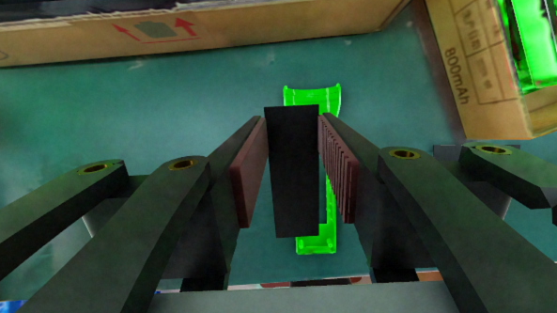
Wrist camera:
Range to the cardboard box at 275,22? -> Approximately 17.6 centimeters.
Give me the side offset to the cardboard box at 275,22, measured from the fingertips. -> Left: 1.3 centimeters.
